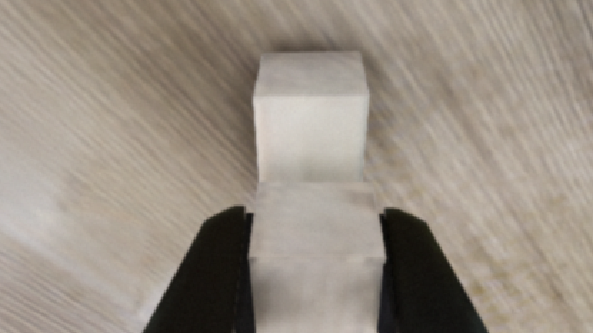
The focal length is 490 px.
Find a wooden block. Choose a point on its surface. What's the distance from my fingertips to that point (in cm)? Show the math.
Where the fingertips would meet: at (315, 241), depth: about 13.0 cm
Wooden block: at (306, 236), depth: about 11.2 cm
Ahead = object depth - fingertip depth = 11.2 - 13.0 = -1.8 cm
Right of the fingertips: about -0.2 cm
Down from the fingertips: about -0.4 cm
Distance = sqrt(ahead^2 + right^2 + down^2) = sqrt((-1.8)^2 + (-0.2)^2 + (-0.4)^2) = 1.9 cm
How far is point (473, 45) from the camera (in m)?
0.149
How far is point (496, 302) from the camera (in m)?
0.219
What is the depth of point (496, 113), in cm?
16.3
